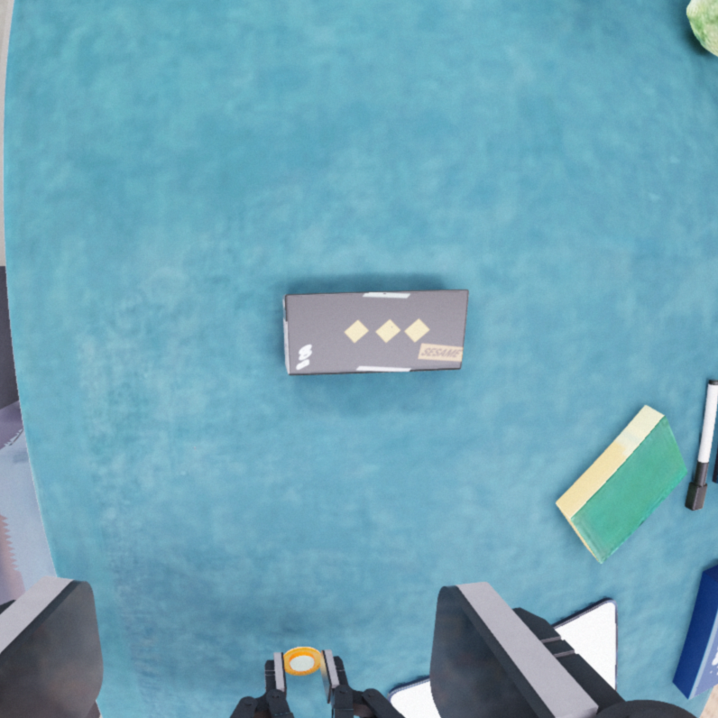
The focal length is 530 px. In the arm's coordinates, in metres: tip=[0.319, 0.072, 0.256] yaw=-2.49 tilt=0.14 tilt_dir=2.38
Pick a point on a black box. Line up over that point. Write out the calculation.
Black box: at (419, 339)
Where the gripper would land: (274, 363)
Error right in the image ~ 0.088 m
Error up in the image ~ 0.018 m
Image right, in the arm's axes = (cos(yaw), sin(yaw)) = (cos(-2.49), sin(-2.49)) = (-0.795, -0.606)
Image up, in the arm's axes = (-sin(yaw), cos(yaw)) = (0.606, -0.795)
Move = error right * image right + error up * image up = 0.088 * (-0.795, -0.606) + 0.018 * (0.606, -0.795) = (-0.059, -0.068) m
Goal = tip + move = (0.319, 0.072) + (-0.059, -0.068) = (0.260, 0.004) m
Length of the move = sqrt((-0.059)**2 + (-0.068)**2) = 0.090 m
Lined up before the move (within 0.02 m)? 0.090 >= 0.02, so no
